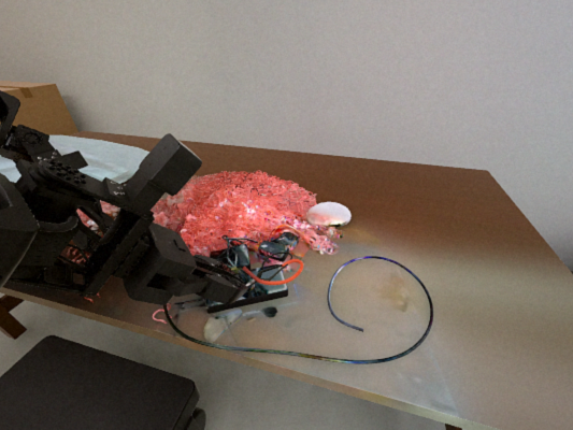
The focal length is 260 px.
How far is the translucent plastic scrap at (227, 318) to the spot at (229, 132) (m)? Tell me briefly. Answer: approx 1.435 m
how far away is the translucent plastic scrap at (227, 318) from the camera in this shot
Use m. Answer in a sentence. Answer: It's roughly 0.474 m from the lens.
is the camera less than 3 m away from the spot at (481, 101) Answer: yes
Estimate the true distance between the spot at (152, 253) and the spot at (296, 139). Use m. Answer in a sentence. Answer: It's about 1.362 m.
